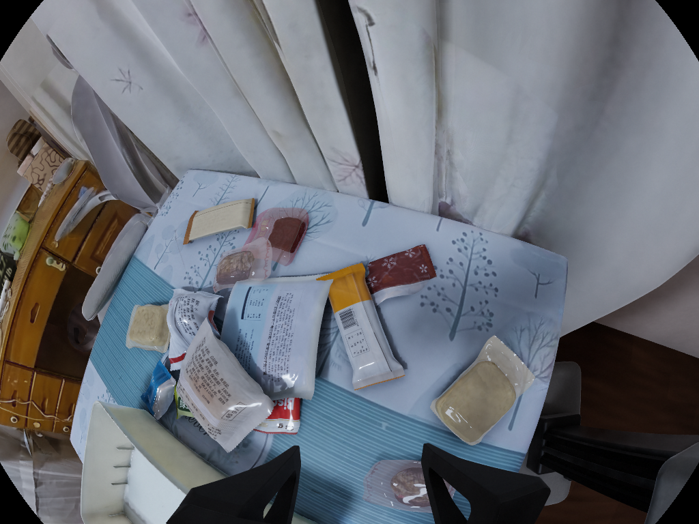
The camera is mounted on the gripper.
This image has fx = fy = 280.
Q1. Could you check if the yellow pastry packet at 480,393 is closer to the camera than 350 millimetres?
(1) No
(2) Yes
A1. (2) Yes

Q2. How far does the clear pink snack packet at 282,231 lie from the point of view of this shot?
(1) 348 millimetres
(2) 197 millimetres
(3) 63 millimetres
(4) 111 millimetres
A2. (1) 348 millimetres

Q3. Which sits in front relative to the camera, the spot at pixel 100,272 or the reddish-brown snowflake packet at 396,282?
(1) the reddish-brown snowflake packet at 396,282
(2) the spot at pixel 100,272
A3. (1) the reddish-brown snowflake packet at 396,282

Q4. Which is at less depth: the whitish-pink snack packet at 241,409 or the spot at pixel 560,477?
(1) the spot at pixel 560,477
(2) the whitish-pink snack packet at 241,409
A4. (2) the whitish-pink snack packet at 241,409

